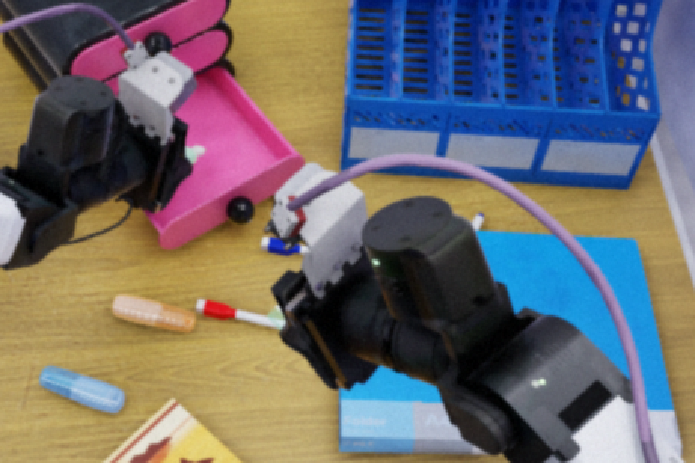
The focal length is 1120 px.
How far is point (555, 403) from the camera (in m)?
0.63
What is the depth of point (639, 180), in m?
1.21
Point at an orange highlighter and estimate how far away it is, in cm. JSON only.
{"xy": [146, 312], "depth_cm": 110.7}
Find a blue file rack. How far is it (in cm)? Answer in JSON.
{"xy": [529, 153], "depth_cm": 116.8}
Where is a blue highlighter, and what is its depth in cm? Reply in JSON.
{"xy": [85, 392], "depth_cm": 105.9}
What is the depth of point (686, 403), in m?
1.07
